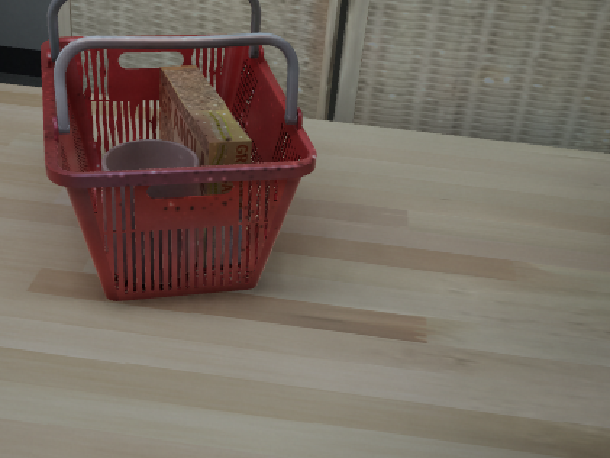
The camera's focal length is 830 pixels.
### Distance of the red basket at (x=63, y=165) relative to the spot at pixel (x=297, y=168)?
About 0.172m

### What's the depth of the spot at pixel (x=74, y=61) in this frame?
About 0.786m

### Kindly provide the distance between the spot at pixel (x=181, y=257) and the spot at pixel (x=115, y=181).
About 0.101m

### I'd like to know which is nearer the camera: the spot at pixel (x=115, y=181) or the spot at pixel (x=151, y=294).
The spot at pixel (x=115, y=181)

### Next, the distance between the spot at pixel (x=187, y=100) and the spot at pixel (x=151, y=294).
About 0.170m

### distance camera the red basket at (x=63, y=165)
About 0.601m

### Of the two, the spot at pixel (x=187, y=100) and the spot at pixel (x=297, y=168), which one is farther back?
The spot at pixel (x=187, y=100)

